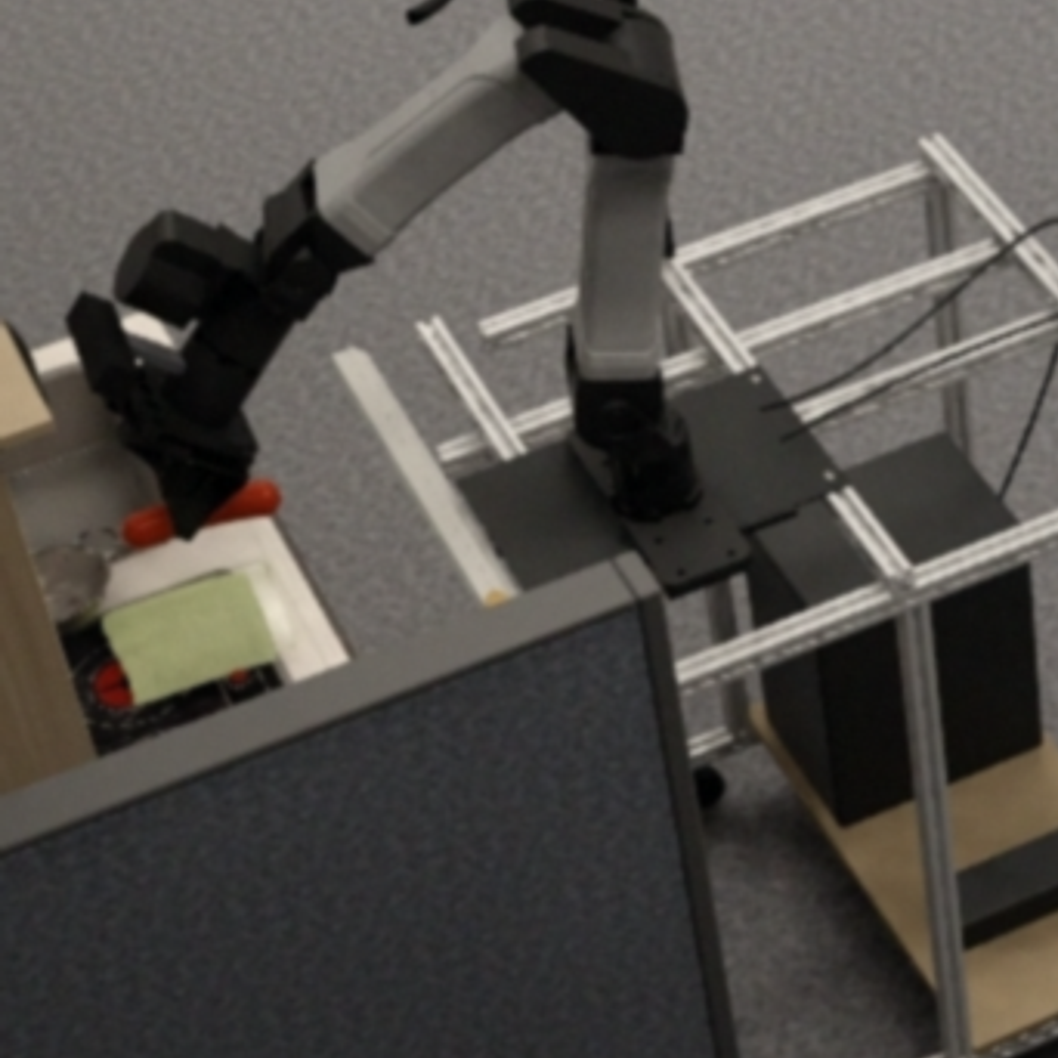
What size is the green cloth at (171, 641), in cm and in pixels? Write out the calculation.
Actual span ≈ 10.9 cm
Edge pixels: (117, 660), (262, 612)
Span in pixels = √((262 − 117)² + (660 − 612)²) = 153 px
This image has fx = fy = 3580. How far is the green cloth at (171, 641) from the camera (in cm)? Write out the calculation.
Depth = focal length × actual span / span in pixels = 3580 × 10.9 / 153 = 255.0 cm
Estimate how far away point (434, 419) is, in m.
3.77
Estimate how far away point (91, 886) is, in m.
2.18
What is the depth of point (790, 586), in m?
3.02
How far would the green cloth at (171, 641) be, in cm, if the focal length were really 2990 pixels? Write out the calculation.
Depth = focal length × actual span / span in pixels = 2990 × 10.9 / 153 = 213.0 cm
